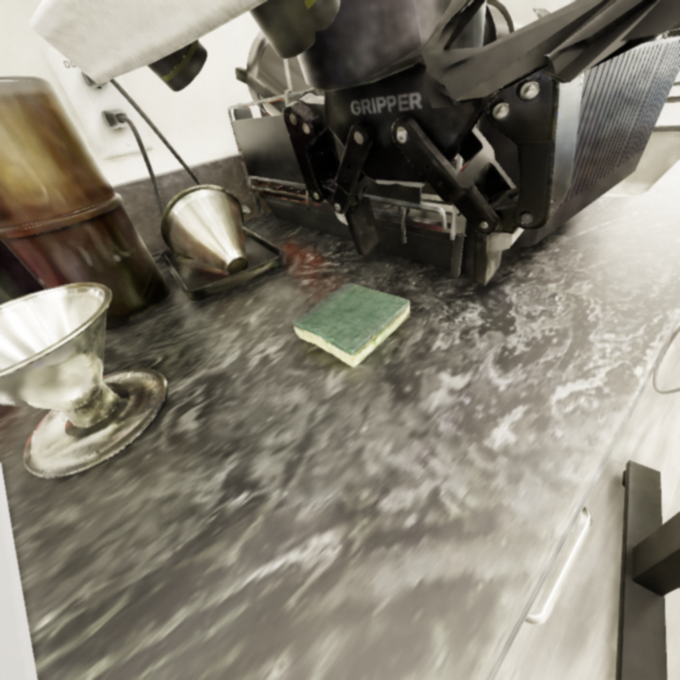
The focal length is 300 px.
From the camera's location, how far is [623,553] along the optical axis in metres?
0.746

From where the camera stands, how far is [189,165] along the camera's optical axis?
49.9 cm

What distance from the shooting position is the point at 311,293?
33.1 cm

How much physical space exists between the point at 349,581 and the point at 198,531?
81 millimetres

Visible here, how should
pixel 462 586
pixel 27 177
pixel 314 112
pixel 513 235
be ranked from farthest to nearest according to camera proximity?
pixel 27 177 → pixel 314 112 → pixel 513 235 → pixel 462 586

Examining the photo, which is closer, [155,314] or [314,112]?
[314,112]

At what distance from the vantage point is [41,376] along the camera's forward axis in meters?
0.164

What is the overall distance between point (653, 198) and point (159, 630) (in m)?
0.628

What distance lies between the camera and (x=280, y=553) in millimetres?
145

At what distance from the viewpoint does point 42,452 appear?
0.209 metres

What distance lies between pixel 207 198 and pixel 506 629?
42.6cm

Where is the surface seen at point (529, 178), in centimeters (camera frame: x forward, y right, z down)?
(12.1, 7.5, -6.4)

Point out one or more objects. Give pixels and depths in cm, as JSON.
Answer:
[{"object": "brown canister", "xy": [116, 236], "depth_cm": 30.2}]

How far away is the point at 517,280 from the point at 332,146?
0.211 meters

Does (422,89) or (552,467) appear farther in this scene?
(552,467)

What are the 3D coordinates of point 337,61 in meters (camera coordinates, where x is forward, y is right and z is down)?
(0.109, -0.001, -0.100)

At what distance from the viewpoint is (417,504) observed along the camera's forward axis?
0.503ft

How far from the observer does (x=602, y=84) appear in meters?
0.195
